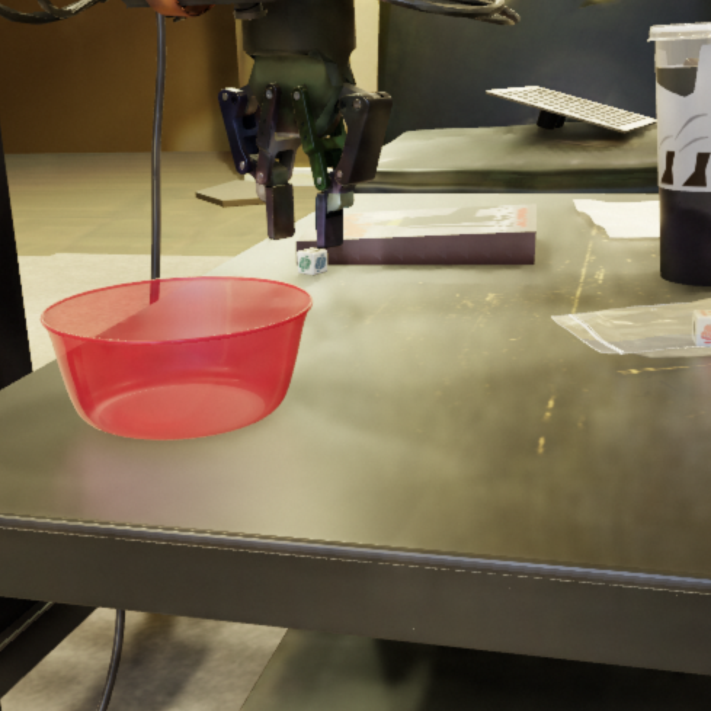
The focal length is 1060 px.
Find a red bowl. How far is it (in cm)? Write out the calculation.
Location: (156, 362)
Edge pixels: (59, 367), (297, 349)
Apparent size = sqrt((297 - 59)^2 + (367 - 349)^2) = 239 px
Physical size ≈ 10.0 cm
Distance from the camera = focal length * physical size / apparent size = 1060 * 10.0 / 239 = 44.4 cm
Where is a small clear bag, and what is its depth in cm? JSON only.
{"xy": [691, 329], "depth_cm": 52.6}
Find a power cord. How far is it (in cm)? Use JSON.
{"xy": [156, 127], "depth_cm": 85.8}
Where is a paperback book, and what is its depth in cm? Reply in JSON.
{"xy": [368, 231], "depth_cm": 78.7}
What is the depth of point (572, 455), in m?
0.414
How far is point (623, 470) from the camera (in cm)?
39.9
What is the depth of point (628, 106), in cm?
183.2
